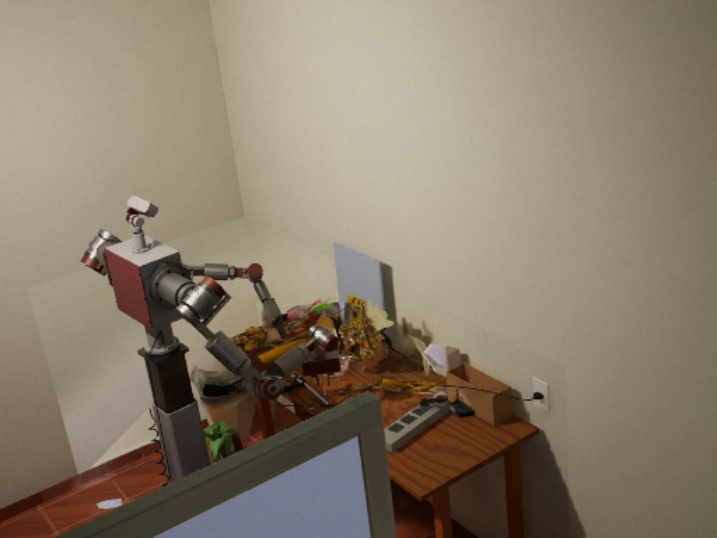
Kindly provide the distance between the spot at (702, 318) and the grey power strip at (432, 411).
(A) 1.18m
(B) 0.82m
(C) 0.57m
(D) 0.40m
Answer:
A
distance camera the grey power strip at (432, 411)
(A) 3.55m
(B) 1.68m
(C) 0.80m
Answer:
A
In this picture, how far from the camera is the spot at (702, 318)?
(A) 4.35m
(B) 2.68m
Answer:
B
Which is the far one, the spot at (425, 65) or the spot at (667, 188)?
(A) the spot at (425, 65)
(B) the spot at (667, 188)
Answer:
A
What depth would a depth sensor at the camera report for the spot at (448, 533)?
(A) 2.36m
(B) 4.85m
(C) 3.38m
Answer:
C
